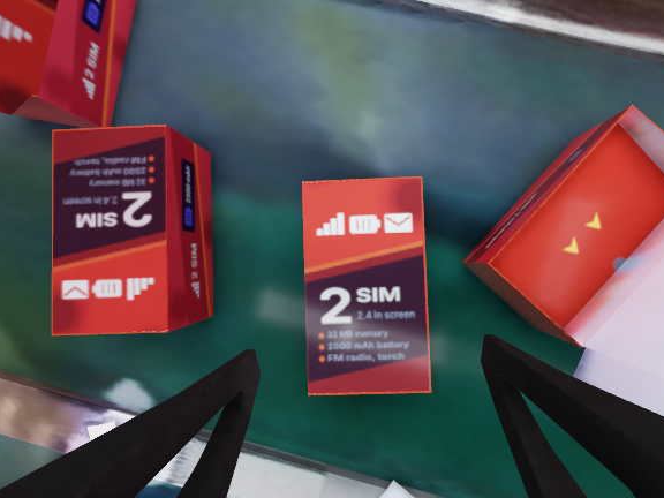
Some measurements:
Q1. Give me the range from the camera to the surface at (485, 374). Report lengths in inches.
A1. About 3.8 inches.

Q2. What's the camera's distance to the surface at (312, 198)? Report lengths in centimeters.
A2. It's about 18.6 centimeters away.

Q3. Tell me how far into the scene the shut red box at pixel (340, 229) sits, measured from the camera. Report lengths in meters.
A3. 0.182 meters, roughly.

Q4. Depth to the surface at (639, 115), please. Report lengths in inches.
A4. The depth is 6.1 inches.

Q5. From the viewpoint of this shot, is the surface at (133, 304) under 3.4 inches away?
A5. No

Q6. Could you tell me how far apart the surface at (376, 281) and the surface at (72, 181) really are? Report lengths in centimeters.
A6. 21.9 centimeters or so.

